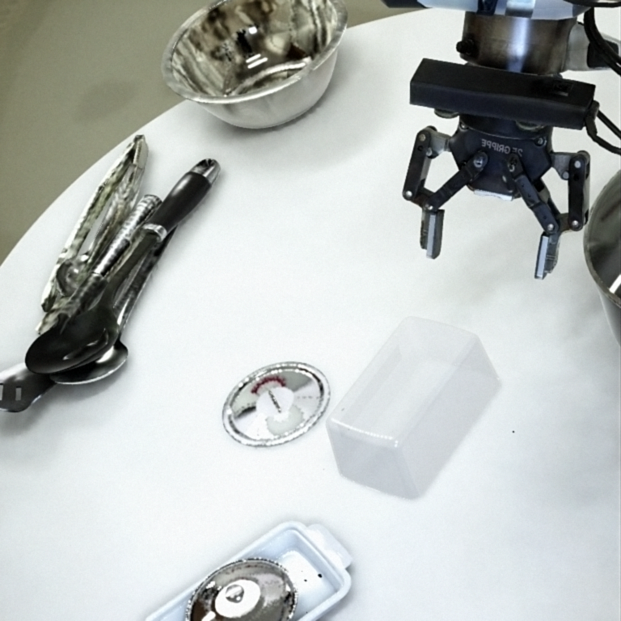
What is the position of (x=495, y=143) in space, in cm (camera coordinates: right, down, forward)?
(14.5, -13.1, 150.9)

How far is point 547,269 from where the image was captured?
60.12 inches

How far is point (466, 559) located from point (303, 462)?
0.193 metres

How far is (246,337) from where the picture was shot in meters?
1.782

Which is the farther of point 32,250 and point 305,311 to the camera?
point 32,250

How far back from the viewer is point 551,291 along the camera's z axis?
5.597 feet

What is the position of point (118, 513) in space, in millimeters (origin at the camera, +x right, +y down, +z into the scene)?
(-166, 176, 1671)

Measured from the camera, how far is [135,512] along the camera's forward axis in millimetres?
1666

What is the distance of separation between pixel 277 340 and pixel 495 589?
0.373m

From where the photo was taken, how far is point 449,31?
2.024 m

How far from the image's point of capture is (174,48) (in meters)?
2.013

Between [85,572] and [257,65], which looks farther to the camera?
[257,65]

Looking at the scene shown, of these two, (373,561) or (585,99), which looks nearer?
(585,99)

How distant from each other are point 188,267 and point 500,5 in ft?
1.948

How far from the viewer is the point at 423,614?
4.911 ft

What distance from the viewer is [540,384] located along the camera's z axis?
1631 mm

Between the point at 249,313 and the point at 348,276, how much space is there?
99 mm
